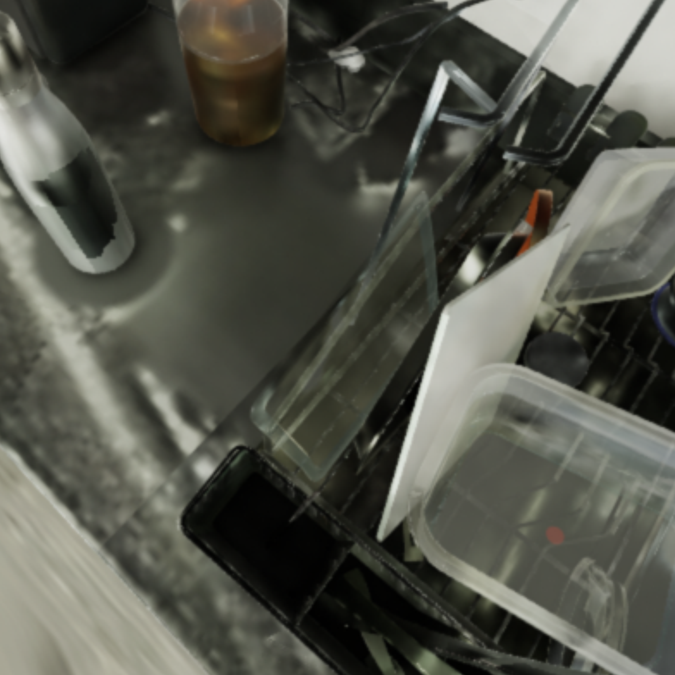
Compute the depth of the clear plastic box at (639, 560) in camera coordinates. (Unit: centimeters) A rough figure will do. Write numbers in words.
thirty-five centimetres
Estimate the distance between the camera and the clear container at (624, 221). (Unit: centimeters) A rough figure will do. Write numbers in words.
forty-eight centimetres
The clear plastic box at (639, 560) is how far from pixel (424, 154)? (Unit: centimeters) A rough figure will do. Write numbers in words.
forty-six centimetres
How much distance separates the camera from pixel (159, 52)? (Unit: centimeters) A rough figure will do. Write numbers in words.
sixty-four centimetres
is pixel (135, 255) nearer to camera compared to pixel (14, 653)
yep
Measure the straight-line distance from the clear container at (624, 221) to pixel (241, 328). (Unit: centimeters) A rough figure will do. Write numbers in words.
thirty-six centimetres
